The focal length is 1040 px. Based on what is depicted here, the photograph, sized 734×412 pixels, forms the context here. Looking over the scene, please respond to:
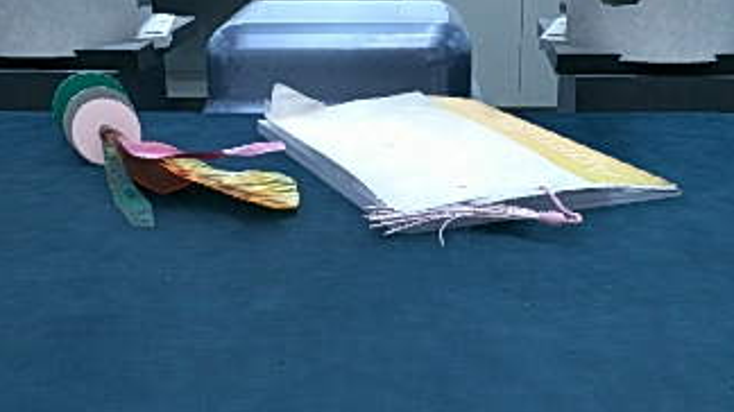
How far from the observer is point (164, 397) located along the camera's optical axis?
30.7 cm

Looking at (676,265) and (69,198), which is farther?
(69,198)

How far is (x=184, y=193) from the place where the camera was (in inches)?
20.00

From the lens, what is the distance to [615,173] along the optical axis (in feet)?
1.656

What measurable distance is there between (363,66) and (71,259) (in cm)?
47.5

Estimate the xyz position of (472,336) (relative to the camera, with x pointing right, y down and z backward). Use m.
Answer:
(0.035, 0.044, -0.346)

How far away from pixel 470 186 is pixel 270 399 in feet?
0.616

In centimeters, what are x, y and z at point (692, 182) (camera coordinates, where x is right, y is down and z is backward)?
(16.3, -1.2, -51.9)

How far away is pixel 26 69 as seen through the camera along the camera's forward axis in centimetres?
85.0

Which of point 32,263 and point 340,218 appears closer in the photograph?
point 32,263

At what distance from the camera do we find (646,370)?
320 millimetres

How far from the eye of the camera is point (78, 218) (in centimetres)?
47.2

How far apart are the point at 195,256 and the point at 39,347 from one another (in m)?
0.093

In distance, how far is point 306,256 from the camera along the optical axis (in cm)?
42.1

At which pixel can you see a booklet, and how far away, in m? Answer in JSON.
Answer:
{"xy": [352, 152], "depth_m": 0.521}

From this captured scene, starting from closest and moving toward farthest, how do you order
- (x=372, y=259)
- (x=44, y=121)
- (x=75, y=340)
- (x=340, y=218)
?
1. (x=75, y=340)
2. (x=372, y=259)
3. (x=340, y=218)
4. (x=44, y=121)

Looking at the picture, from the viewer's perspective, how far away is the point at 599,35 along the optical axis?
82.1cm

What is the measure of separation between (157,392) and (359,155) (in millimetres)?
229
